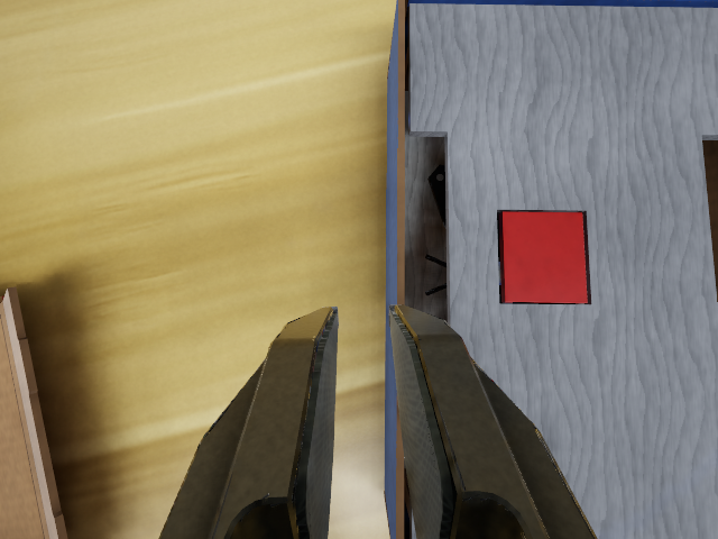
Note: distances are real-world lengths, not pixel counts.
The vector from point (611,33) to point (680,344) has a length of 11.5 cm.
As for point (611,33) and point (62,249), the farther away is point (62,249).
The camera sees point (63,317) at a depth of 18.1 cm.
